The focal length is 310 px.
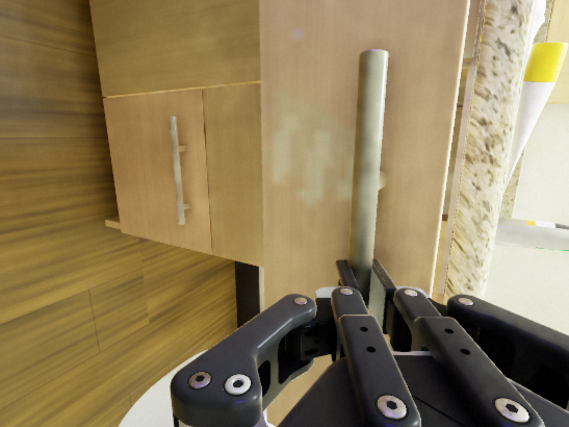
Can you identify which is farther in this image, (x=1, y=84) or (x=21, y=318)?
(x=21, y=318)

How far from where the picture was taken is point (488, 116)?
32.6 centimetres

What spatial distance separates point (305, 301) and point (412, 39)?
0.423ft

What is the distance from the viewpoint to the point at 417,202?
0.519 feet

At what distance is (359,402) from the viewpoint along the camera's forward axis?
2.70 inches

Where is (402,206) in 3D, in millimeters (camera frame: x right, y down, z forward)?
(62, -4, 163)

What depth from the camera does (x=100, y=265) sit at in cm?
82.1

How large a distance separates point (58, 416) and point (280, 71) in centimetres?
100.8

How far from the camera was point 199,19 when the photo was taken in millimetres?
511

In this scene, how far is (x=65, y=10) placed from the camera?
2.256ft

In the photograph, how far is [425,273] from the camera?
16.3 cm

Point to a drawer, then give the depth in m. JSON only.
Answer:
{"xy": [140, 134], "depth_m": 0.645}

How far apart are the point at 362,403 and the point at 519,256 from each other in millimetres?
958

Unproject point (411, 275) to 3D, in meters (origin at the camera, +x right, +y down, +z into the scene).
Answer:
(0.069, 0.034, 0.168)

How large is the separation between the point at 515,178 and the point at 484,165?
1.826 ft

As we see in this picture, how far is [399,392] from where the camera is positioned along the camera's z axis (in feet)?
0.225

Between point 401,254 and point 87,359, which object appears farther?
point 87,359

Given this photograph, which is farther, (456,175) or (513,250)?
(513,250)
